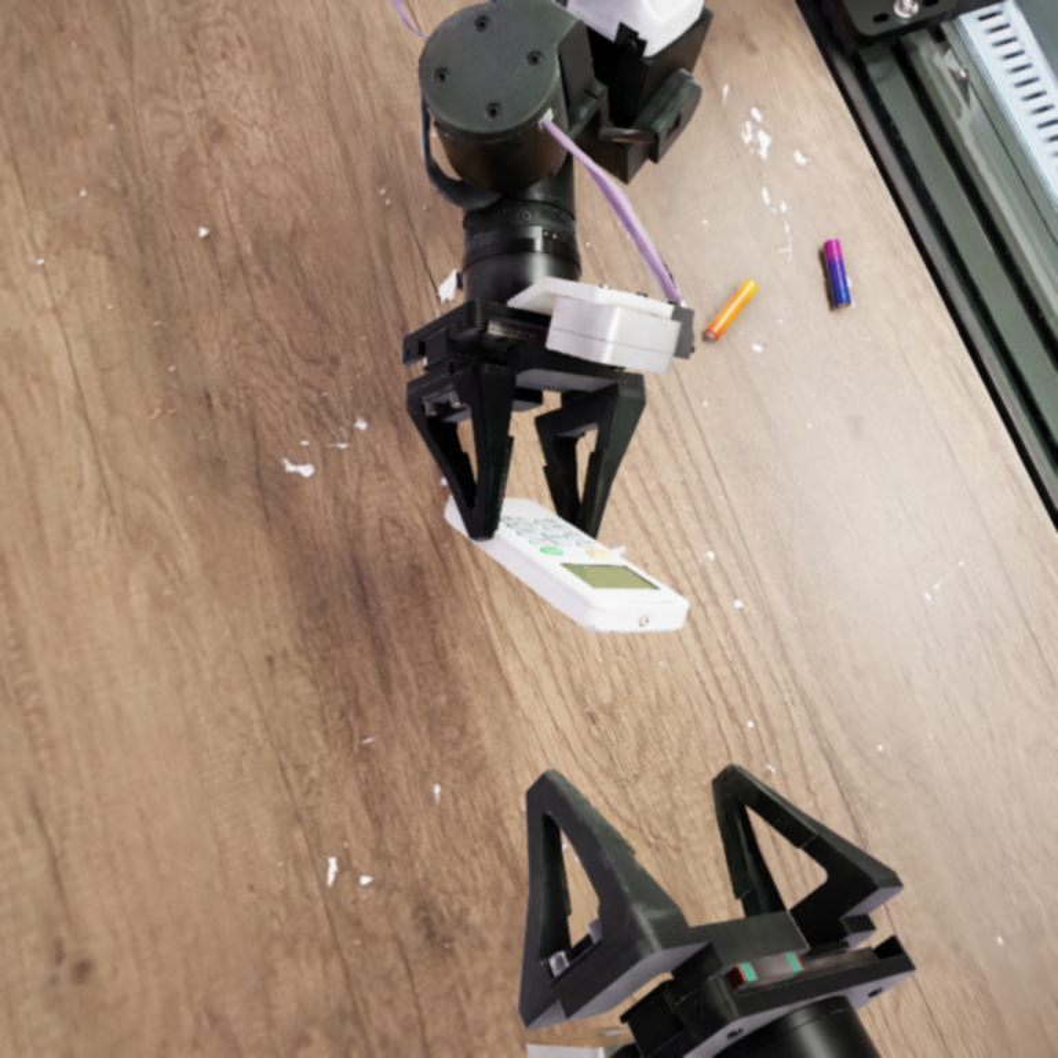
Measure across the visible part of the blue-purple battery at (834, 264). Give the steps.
Physical span ≈ 4.5 cm
Opposite edges: (830, 239), (843, 308)
Apparent span = √((843 - 830)² + (308 - 239)²) = 70 px
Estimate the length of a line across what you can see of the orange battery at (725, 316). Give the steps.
Physical span ≈ 4.5 cm
Opposite edges: (709, 337), (753, 282)
Apparent span = √((753 - 709)² + (337 - 282)²) = 70 px
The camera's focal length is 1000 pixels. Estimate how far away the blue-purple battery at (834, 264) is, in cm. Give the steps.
Distance from the camera = focal length · physical span / apparent span = 1000 · 4.5 / 70 = 64.3 cm
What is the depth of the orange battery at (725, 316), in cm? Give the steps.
Distance from the camera = focal length · physical span / apparent span = 1000 · 4.5 / 70 = 64.3 cm
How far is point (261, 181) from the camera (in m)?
0.659
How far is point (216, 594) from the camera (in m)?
0.595
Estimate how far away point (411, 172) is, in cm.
65.8
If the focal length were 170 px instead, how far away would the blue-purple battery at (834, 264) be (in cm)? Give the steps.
Distance from the camera = focal length · physical span / apparent span = 170 · 4.5 / 70 = 10.9 cm
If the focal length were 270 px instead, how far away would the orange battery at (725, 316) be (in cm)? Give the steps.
Distance from the camera = focal length · physical span / apparent span = 270 · 4.5 / 70 = 17.4 cm
